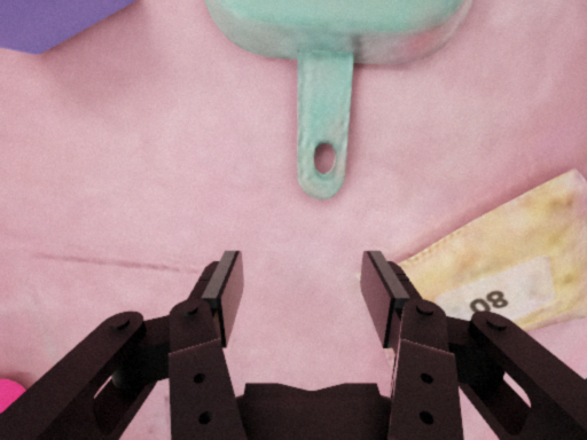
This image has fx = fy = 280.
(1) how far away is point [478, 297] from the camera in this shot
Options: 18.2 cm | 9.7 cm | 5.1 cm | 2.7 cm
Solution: 18.2 cm
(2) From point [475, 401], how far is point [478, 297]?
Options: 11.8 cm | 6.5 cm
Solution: 11.8 cm
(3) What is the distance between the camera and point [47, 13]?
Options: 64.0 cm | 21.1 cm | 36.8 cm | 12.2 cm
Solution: 12.2 cm
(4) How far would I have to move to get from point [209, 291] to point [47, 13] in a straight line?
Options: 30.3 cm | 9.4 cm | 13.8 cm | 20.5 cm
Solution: 13.8 cm
